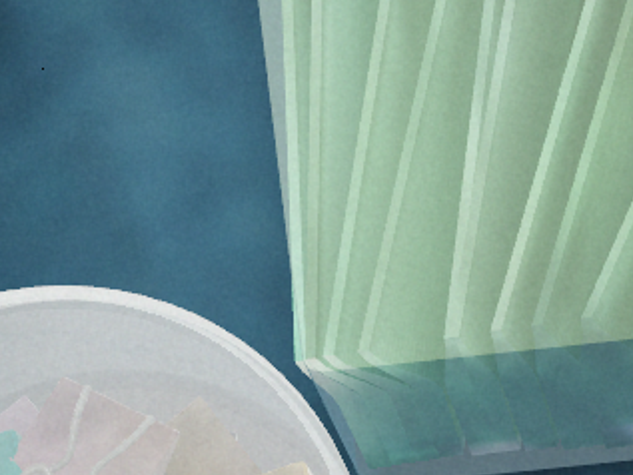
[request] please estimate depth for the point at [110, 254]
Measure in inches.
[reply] Approximately 21.1 inches.
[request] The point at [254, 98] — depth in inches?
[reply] Approximately 21.3 inches.
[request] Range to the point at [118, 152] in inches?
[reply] Approximately 21.3 inches.
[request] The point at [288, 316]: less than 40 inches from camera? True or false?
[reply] True.
